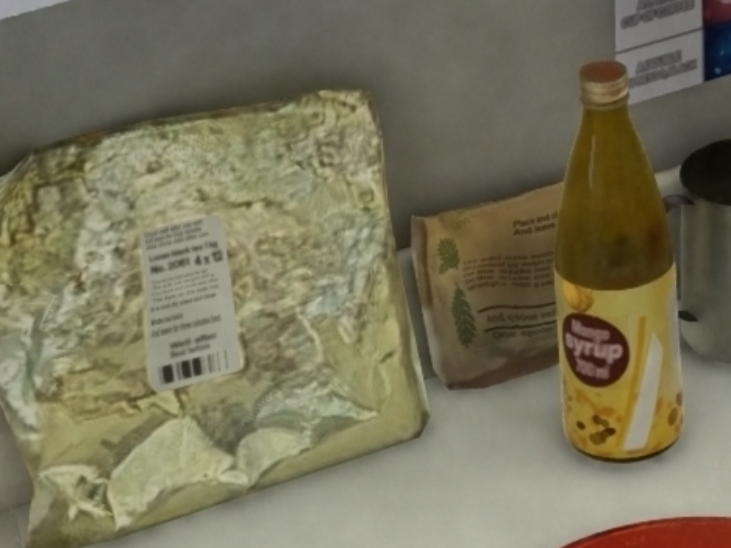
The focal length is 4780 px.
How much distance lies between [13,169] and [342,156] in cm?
21.8

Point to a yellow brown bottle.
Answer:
(617, 341)

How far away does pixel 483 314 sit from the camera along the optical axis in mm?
3114

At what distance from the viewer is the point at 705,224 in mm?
3117

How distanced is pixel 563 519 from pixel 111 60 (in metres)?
0.406

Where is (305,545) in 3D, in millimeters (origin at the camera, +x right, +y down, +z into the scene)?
(-38, 172, 3021)

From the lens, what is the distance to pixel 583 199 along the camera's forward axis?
298.0cm

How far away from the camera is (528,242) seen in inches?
123.61

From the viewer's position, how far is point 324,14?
3027 mm

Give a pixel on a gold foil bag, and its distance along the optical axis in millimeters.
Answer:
(264, 316), 3042 millimeters

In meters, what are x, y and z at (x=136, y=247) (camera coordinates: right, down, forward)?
(-0.143, -0.017, 3.003)

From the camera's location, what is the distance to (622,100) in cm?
295.8

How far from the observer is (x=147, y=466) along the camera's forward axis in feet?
9.964

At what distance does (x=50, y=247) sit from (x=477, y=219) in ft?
0.968

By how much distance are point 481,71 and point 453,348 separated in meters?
0.185

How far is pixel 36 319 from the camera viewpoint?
2994mm
